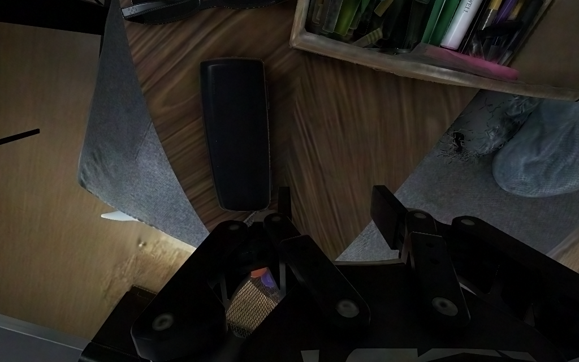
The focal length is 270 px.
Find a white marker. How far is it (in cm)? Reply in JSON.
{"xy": [465, 14], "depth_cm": 20.6}
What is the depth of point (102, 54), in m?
0.736
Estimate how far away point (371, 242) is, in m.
0.912
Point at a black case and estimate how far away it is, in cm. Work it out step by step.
Position in the image: (234, 129)
Endpoints: (231, 57), (242, 212)
Size in the image = sqrt((242 - 231)**2 + (212 - 57)**2) = 155 px
True size ~ 15.1 cm
Depth = focal length * true size / size in the image = 270 * 15.1 / 155 = 26.3 cm
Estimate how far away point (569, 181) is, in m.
0.728
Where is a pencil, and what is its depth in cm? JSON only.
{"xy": [490, 15], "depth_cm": 20.9}
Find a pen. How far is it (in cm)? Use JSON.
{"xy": [536, 5], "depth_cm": 20.3}
